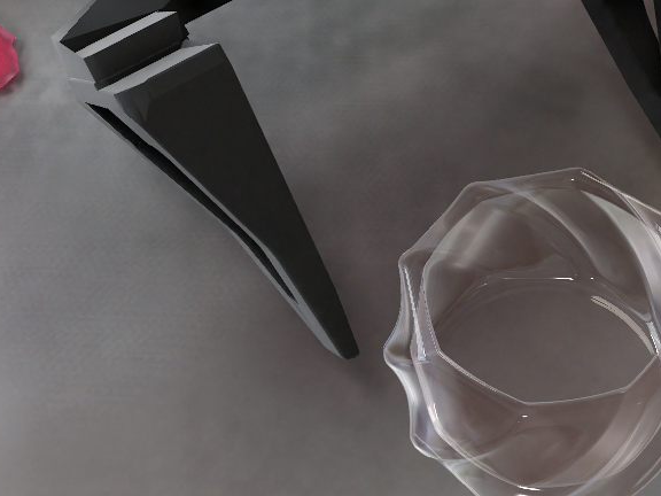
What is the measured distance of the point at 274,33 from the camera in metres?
0.418

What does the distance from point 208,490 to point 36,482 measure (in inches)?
1.60

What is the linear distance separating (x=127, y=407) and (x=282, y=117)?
91mm

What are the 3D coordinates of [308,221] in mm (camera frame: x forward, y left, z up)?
(384, 6, 7)

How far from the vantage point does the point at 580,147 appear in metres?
0.389

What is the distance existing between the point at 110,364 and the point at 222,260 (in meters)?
0.038

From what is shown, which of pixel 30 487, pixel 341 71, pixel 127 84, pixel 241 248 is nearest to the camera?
pixel 127 84

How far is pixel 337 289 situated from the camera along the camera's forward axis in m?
0.373

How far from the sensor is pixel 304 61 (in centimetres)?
41.2

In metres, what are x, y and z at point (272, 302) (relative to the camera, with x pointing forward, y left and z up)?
(0.372, 0.014, -0.013)

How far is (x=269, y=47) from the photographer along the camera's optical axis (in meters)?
0.416

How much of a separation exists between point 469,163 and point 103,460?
4.68 inches

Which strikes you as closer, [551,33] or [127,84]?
[127,84]

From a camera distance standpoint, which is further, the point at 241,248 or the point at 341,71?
the point at 341,71

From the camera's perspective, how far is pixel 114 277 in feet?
1.249

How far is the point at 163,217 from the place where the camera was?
15.31 inches

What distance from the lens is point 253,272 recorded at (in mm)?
378
